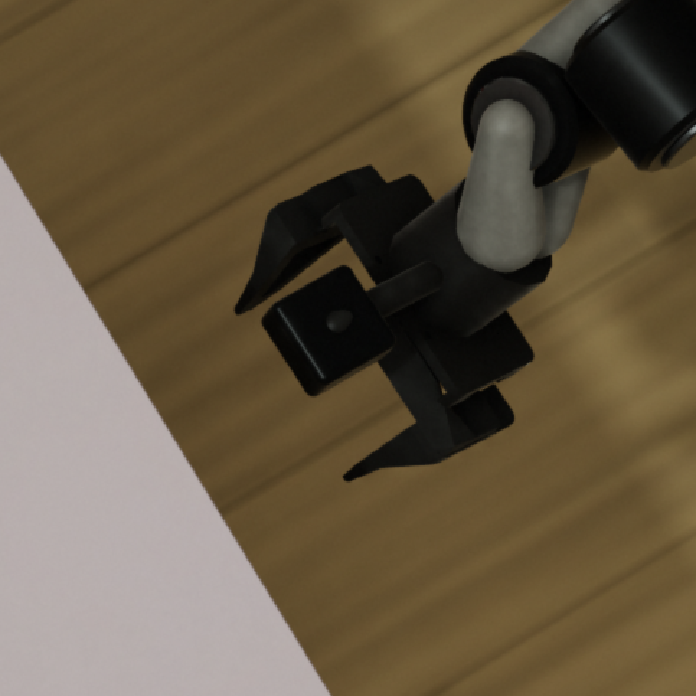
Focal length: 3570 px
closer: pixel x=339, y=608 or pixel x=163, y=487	Pixel x=163, y=487.
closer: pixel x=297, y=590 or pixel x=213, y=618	Pixel x=213, y=618.
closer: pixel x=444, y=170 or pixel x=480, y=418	Pixel x=480, y=418.
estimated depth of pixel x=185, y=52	2.20 meters.
